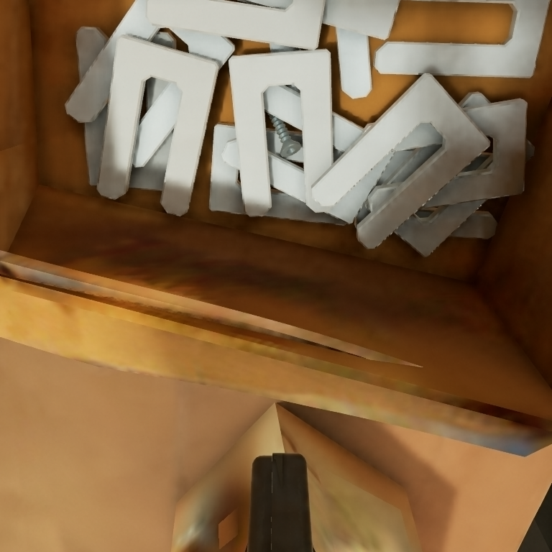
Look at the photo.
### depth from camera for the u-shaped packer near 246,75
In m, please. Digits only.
0.162

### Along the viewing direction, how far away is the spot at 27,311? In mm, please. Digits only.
136

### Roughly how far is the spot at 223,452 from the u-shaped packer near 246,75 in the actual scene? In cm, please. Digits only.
17.1

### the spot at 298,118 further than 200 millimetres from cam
No.

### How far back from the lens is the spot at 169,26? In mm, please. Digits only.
157

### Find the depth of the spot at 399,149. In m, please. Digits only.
0.172

